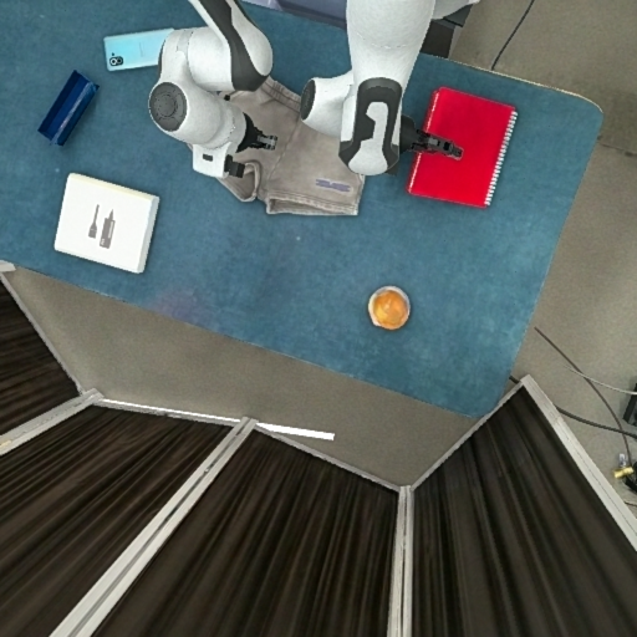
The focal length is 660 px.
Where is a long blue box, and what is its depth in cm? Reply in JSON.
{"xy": [67, 120], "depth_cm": 143.6}
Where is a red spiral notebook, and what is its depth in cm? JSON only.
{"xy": [487, 128], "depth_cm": 134.9}
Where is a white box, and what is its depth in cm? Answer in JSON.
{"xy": [110, 235], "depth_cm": 146.7}
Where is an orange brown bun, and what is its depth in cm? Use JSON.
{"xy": [385, 314], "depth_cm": 140.5}
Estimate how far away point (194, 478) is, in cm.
174.9
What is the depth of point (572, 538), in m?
1.22
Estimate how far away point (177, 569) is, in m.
1.37
